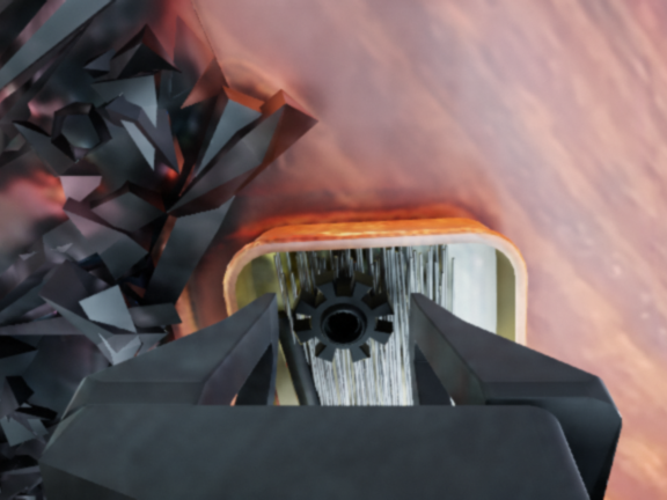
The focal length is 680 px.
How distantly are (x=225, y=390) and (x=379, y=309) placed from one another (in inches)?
2.56

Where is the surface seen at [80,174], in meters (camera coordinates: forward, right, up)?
(0.160, -0.059, 0.018)

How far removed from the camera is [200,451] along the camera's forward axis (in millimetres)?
90

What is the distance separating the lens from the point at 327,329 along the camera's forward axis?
0.172 metres

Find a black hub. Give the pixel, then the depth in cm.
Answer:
(353, 318), 17.5 cm

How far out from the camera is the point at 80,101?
15.1cm

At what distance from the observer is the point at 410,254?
6.98 inches

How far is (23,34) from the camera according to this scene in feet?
0.481

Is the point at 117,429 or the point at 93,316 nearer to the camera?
the point at 117,429

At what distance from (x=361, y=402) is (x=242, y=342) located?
0.274 ft

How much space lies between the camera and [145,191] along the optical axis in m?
0.165

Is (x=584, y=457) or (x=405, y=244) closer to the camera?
(x=584, y=457)

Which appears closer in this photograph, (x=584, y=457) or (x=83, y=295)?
(x=584, y=457)

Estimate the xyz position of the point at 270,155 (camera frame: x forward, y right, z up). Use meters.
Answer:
(0.154, -0.014, 0.021)

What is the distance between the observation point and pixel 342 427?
0.301ft

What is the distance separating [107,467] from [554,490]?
2.21 inches

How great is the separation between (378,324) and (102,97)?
0.086 m

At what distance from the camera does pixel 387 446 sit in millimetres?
90
